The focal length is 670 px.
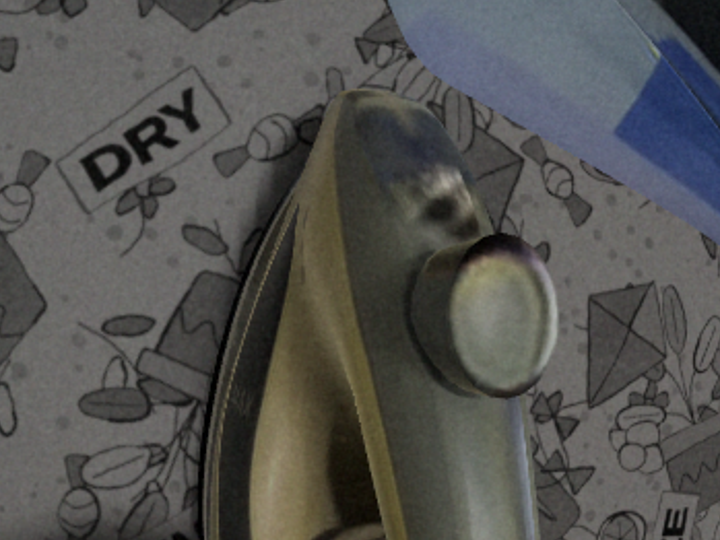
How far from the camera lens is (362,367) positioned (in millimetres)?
129

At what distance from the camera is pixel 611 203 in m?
0.264

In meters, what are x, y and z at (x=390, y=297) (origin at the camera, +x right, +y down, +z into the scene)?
(0.006, 0.005, 0.125)

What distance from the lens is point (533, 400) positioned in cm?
25.4

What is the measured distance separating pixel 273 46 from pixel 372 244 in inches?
5.20

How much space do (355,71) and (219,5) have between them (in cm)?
5.7

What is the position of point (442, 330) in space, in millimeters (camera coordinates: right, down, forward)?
(13, 9, 104)

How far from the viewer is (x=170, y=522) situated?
22.3 cm

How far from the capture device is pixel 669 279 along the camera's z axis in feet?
0.885

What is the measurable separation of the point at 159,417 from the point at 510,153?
16.3cm

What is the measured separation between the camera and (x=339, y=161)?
0.521ft

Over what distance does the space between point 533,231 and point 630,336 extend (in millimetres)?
63

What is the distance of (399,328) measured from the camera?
121 mm

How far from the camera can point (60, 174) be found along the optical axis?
218mm

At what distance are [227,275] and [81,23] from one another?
0.106 meters

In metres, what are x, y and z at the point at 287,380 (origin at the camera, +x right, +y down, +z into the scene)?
(-0.019, 0.028, 0.171)

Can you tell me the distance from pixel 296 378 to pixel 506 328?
3.13 inches

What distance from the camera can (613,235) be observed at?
264 mm
